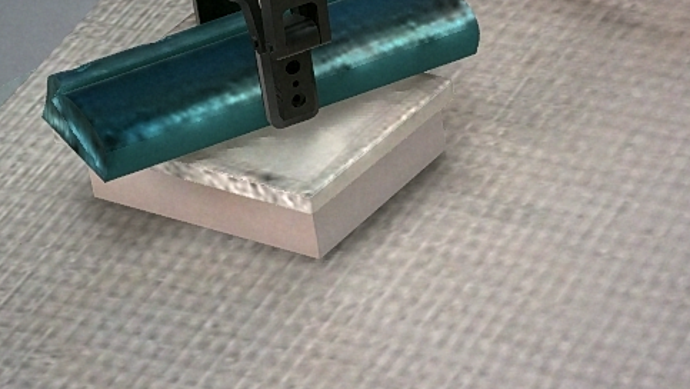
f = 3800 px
### Estimate the camera's range to the dark teal half-cylinder located at (173, 109). In m, please.
1.56

### Quick one: depth of the spot at (277, 200)? In m, please.
1.55

### how far away is the dark teal half-cylinder located at (173, 109) from the spot at (417, 45)
In m, please.
0.11

### the depth at the spot at (266, 225)? In m, please.
1.58

